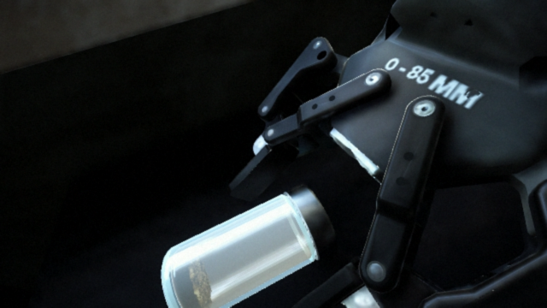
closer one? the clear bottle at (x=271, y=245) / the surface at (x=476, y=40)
The surface at (x=476, y=40).
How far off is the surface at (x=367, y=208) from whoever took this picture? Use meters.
0.162 m.
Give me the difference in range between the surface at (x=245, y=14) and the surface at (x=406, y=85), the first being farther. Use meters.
0.118 m.
